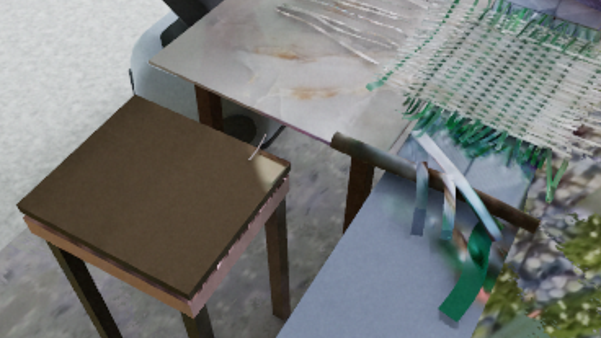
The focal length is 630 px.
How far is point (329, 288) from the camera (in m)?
0.971
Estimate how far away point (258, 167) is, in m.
1.284
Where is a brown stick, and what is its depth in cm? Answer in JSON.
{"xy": [386, 162], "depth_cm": 109.6}
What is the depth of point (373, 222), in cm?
104.8
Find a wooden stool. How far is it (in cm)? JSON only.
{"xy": [157, 178], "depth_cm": 125.6}
